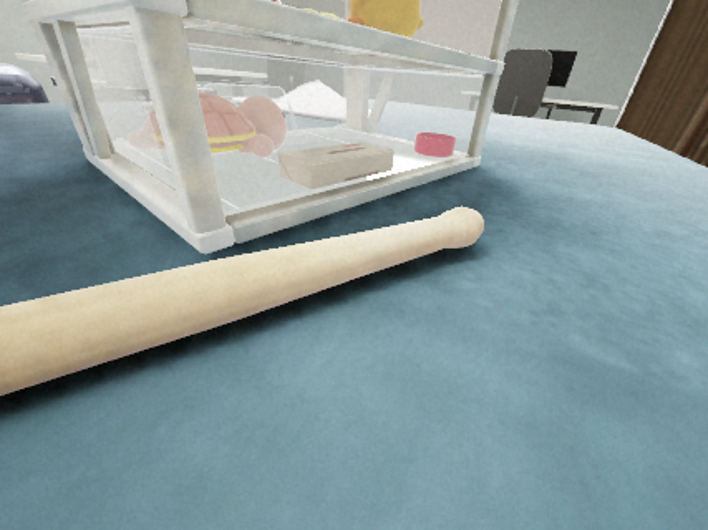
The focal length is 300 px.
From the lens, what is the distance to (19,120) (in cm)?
28.0

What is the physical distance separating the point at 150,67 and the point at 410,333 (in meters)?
0.089

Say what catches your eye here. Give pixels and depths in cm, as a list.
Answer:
- wooden drumstick (45, 340): 5.6 cm

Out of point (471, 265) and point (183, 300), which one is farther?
point (471, 265)

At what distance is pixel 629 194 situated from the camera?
7.33 inches

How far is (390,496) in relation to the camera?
0.147 feet

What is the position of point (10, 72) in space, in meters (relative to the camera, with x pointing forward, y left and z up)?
(0.466, 0.476, 0.270)

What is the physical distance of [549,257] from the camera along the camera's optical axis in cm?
10.9

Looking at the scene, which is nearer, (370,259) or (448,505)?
(448,505)

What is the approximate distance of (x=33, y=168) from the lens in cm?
17.2

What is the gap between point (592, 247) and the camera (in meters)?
0.117

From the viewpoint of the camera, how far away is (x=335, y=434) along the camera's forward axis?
53mm

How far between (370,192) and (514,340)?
0.324 ft

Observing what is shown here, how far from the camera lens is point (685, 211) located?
0.162 meters

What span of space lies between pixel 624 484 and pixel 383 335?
5.0cm

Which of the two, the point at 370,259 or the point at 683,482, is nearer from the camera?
the point at 683,482

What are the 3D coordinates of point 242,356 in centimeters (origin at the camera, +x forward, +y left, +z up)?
(6.7, 2.4, -2.0)

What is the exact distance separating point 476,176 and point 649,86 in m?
0.875
